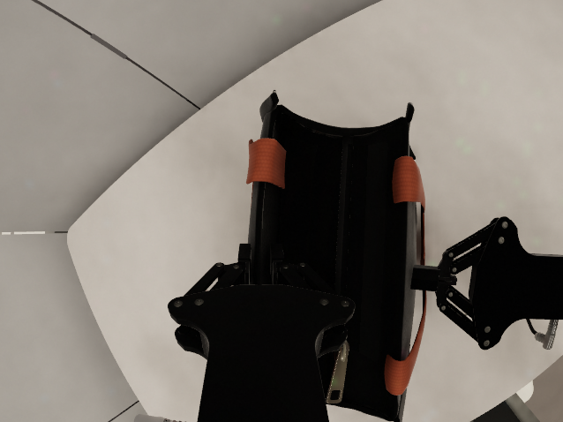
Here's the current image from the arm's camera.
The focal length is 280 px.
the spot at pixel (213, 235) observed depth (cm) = 36.1
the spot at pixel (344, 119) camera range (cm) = 32.7
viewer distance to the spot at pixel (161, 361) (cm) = 37.7
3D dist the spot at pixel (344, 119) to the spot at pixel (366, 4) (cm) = 25.2
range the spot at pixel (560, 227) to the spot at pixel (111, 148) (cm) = 66.4
